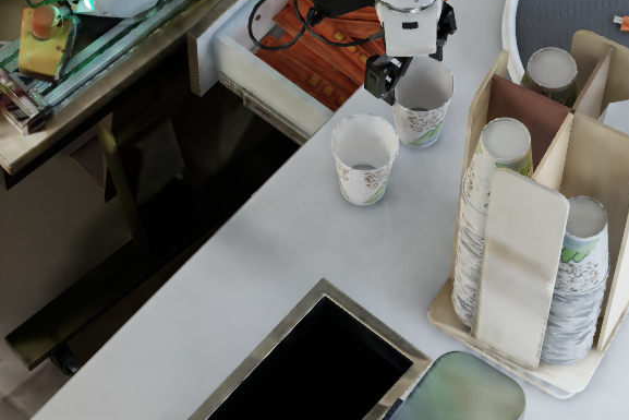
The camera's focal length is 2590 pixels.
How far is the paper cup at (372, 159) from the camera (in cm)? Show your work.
True size ≈ 7.7 cm
Endpoints: (334, 159), (394, 159)
Size in pixels = 394 - 334 = 60 px
Depth = focal length × true size / size in pixels = 2590 × 7.7 / 60 = 332.4 cm
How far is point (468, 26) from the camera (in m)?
3.605
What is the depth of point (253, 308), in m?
3.378
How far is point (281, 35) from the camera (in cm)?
379.1
